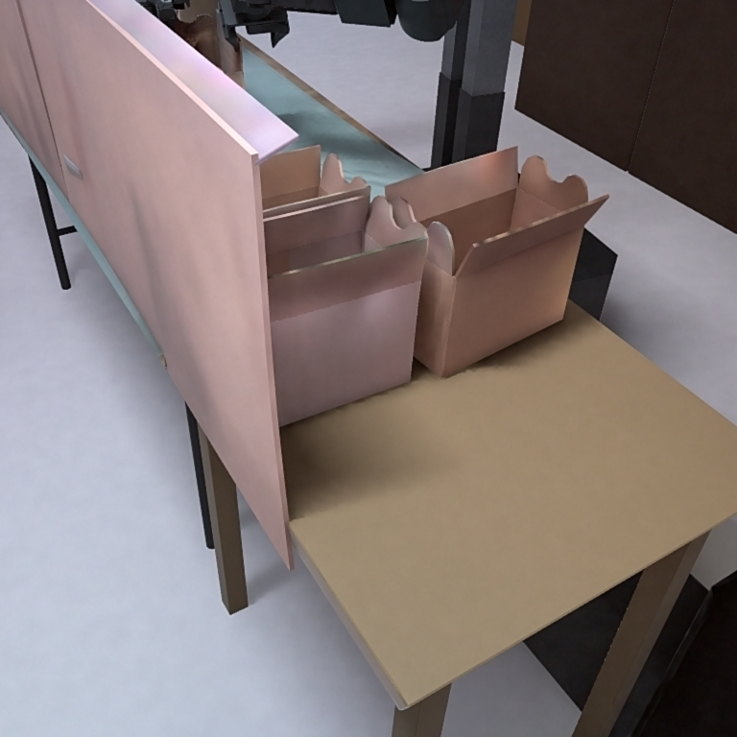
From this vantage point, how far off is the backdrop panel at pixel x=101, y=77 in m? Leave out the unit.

0.83

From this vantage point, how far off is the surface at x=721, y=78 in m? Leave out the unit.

2.31

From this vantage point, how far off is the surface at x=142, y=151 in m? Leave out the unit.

0.78

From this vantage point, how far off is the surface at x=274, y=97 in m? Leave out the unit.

1.68

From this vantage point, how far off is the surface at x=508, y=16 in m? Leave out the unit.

1.56

